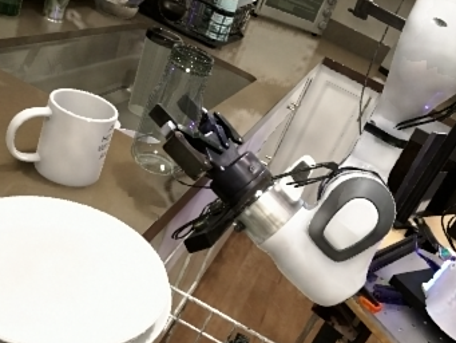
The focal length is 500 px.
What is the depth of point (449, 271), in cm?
90.3
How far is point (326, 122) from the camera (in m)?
2.446
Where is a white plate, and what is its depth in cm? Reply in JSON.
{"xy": [63, 302], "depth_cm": 42.3}
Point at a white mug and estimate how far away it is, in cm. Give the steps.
Location: (83, 145)
Edge pixels: (45, 176), (74, 89)
Size in the image = √((74 - 45)² + (176 - 89)²) = 92 px
True size ≈ 11.6 cm
Distance from the camera = focal length × true size / size in the image = 500 × 11.6 / 92 = 63.0 cm
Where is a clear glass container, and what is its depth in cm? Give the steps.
Location: (182, 64)
Edge pixels: (152, 172), (193, 48)
Size in the image = √((193 - 152)² + (172 - 48)²) = 131 px
True size ≈ 17.2 cm
Distance from the camera = focal length × true size / size in the image = 500 × 17.2 / 131 = 65.6 cm
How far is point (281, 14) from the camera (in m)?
2.499
